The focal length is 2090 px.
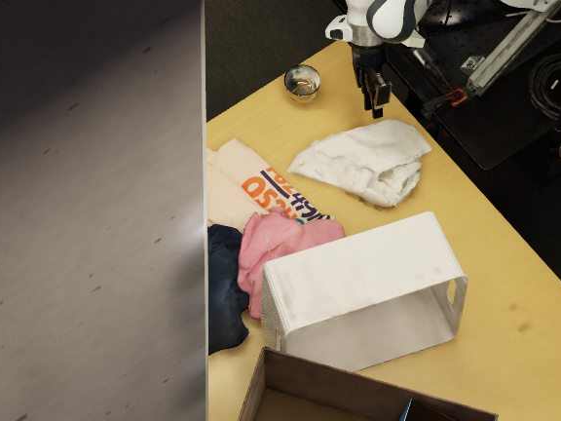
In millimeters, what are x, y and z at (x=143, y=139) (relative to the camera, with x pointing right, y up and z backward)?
(-168, 86, -2559)

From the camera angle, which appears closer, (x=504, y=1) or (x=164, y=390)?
(x=164, y=390)

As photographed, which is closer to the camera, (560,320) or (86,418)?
(86,418)

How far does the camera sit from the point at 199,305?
121.66 inches

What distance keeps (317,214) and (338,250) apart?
351mm

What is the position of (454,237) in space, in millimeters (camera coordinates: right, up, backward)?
(367, -57, -4408)

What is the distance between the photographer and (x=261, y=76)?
5440 mm

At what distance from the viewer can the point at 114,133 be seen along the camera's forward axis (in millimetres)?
2495

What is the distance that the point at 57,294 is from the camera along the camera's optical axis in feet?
8.987

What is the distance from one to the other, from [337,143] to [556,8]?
0.602 meters

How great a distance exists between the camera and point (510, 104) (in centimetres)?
455.2

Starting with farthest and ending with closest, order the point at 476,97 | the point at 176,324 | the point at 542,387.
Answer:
the point at 476,97
the point at 542,387
the point at 176,324

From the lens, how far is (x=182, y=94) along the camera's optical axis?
253.3 centimetres

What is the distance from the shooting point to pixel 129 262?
2.808 metres

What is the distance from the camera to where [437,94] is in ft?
14.965

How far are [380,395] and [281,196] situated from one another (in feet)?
1.960

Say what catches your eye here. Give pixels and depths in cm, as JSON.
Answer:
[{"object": "white cloth", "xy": [388, 153], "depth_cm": 444.3}, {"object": "cup", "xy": [297, 95], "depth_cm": 450.4}, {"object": "large plastic box", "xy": [353, 304], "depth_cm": 401.4}]

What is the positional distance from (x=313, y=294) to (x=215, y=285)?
1.036ft
